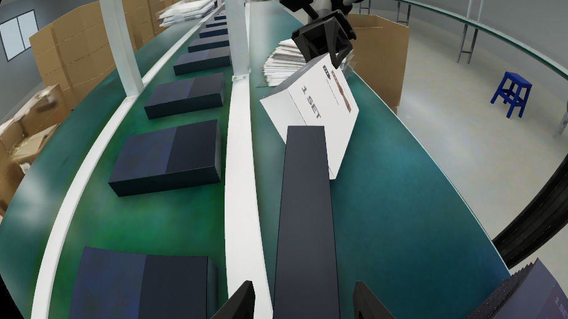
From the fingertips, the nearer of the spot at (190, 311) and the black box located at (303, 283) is the black box located at (303, 283).
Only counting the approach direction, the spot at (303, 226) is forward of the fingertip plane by 0.039 m.
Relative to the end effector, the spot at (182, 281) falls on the left.
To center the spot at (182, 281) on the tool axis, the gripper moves 0.109 m to the left and 0.070 m down.
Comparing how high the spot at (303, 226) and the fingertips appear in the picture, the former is higher.
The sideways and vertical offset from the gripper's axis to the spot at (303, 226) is 0.001 m to the left and 0.011 m up.
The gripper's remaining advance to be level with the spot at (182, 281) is 0.044 m.
